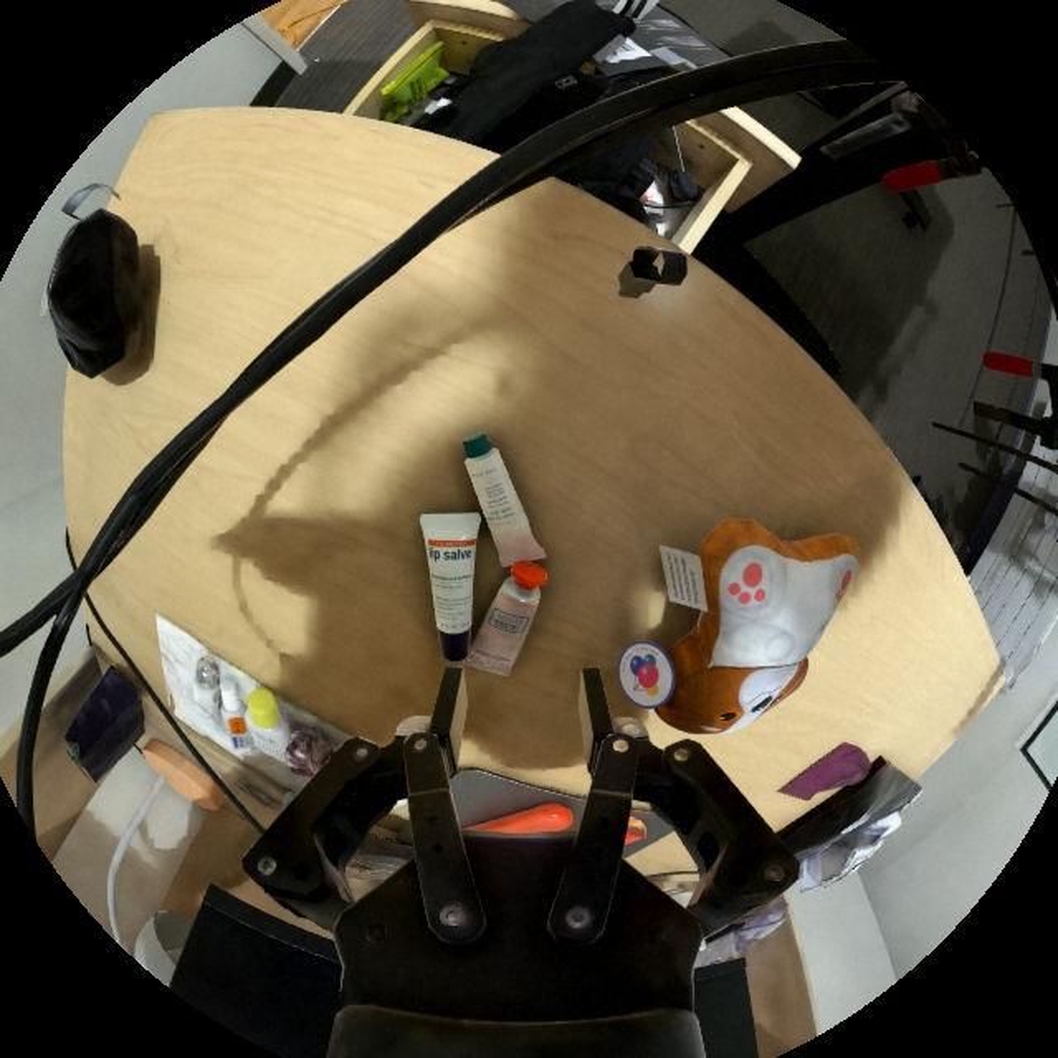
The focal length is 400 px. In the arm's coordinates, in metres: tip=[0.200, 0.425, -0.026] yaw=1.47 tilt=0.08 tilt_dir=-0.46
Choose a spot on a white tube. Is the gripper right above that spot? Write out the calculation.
White tube: pixel (511, 526)
Where the gripper would land: (526, 614)
Gap right in the image ~ -0.007 m
Gap up in the image ~ 0.047 m
Image right, in the arm's axes = (cos(yaw), sin(yaw)) = (cos(1.47), sin(1.47)) = (0.101, 0.995)
Image up, in the arm's axes = (-sin(yaw), cos(yaw)) = (-0.995, 0.101)
Move = gap right * image right + gap up * image up = -0.007 * (0.101, 0.995) + 0.047 * (-0.995, 0.101) = (-0.047, -0.002) m
Target = tip + move = (0.200, 0.425) + (-0.047, -0.002) = (0.153, 0.423) m
Length of the move = sqrt((-0.047)**2 + (-0.002)**2) = 0.047 m
Lined up (within 0.02 m)? 0.047 >= 0.02, so no
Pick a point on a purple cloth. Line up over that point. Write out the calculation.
Purple cloth: pixel (840, 772)
Where the gripper would land: (526, 614)
Gap right in the image ~ 0.346 m
Gap up in the image ~ -0.243 m
Image right, in the arm's axes = (cos(yaw), sin(yaw)) = (cos(1.47), sin(1.47)) = (0.101, 0.995)
Image up, in the arm's axes = (-sin(yaw), cos(yaw)) = (-0.995, 0.101)
Move = gap right * image right + gap up * image up = 0.346 * (0.101, 0.995) + (-0.243) * (-0.995, 0.101) = (0.277, 0.320) m
Target = tip + move = (0.200, 0.425) + (0.277, 0.320) = (0.477, 0.745) m
Length of the move = sqrt(0.277**2 + 0.320**2) = 0.423 m
Lined up before moving (within 0.02 m)? 0.423 >= 0.02, so no
